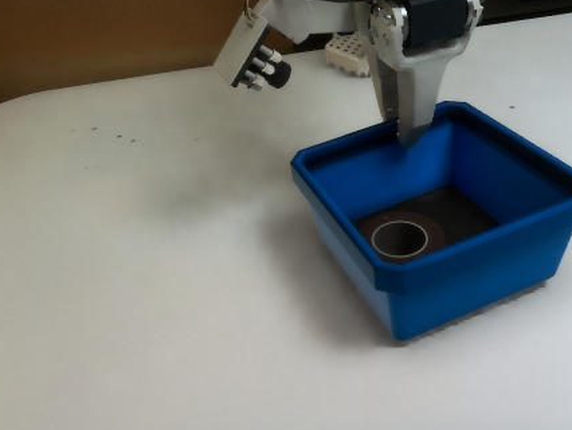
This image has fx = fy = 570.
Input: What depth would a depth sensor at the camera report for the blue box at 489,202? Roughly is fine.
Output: 33 centimeters
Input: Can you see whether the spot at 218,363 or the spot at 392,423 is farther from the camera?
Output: the spot at 218,363
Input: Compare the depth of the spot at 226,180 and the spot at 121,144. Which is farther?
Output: the spot at 121,144
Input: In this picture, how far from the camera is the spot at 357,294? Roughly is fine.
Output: 31 centimeters
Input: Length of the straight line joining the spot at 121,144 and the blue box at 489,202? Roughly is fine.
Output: 30 centimeters
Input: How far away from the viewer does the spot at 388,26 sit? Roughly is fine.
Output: 26 centimeters
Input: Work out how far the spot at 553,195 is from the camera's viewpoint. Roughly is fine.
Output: 28 centimeters
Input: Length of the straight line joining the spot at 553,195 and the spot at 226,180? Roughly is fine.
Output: 22 centimeters
